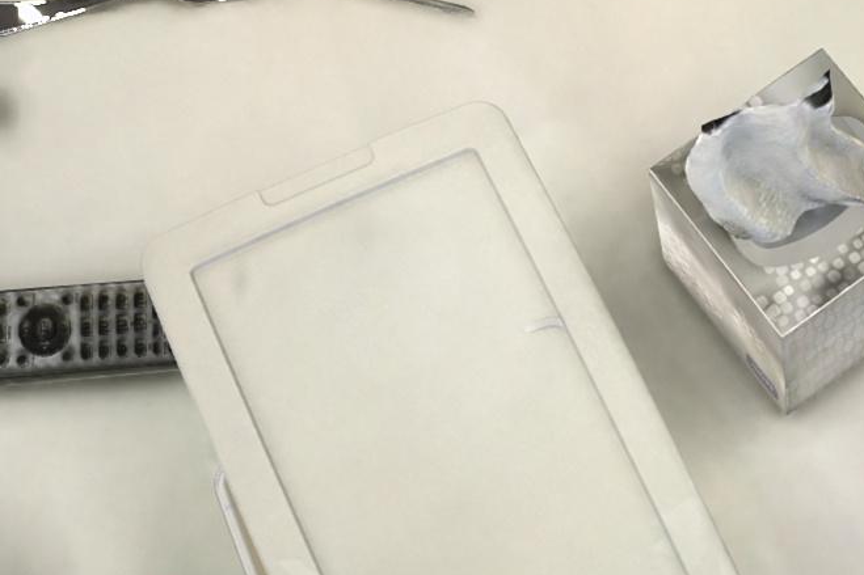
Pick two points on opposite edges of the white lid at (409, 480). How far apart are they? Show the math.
Actual span ≈ 20.5 cm
Edges: (257, 551), (640, 374)
Apparent span = √((640 - 257)² + (551 - 374)²) = 422 px
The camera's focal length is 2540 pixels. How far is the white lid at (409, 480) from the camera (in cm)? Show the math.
Distance = focal length × actual span / apparent span = 2540 × 20.5 / 422 = 123.4 cm
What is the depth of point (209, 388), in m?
1.249
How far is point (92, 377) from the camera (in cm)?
138.0
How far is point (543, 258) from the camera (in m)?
1.269
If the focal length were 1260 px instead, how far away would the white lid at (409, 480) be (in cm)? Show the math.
Distance = focal length × actual span / apparent span = 1260 × 20.5 / 422 = 61.2 cm
